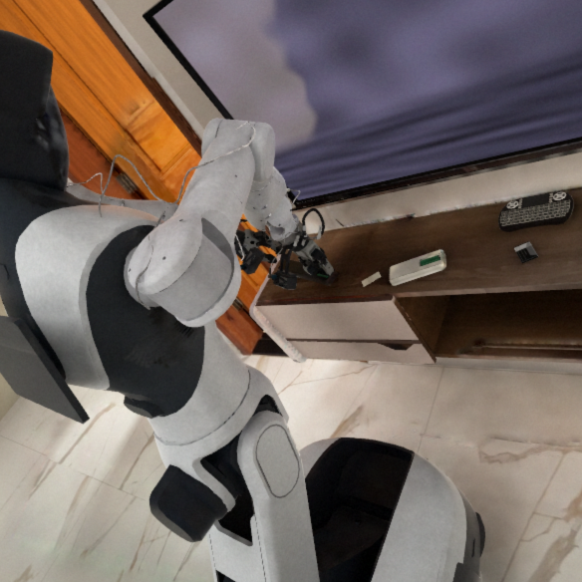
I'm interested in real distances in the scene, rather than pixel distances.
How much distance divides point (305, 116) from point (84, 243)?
591mm

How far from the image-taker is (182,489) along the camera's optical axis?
91.0cm

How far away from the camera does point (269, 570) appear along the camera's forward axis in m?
0.974

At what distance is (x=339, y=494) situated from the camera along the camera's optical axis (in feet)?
4.812

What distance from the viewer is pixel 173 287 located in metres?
0.604

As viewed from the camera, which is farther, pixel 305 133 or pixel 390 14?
pixel 305 133

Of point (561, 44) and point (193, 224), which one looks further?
point (561, 44)

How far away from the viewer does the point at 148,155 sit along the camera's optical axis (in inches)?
83.50

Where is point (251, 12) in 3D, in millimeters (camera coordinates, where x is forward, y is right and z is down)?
(893, -73, -522)

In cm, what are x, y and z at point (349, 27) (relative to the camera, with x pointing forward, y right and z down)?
(84.4, 10.4, -46.8)

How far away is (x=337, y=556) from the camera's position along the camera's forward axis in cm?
123.5

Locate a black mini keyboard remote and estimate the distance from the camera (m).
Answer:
(541, 211), 1.004 m

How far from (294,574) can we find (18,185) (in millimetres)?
900

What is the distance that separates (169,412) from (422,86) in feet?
2.477

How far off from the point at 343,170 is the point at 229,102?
307 millimetres

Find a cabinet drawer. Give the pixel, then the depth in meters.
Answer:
(337, 323), 1.311 meters

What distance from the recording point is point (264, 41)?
933 mm

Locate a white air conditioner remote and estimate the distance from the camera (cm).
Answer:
[398, 274], 112.9 cm

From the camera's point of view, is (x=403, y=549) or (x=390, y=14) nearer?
(x=390, y=14)

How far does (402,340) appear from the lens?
1245mm
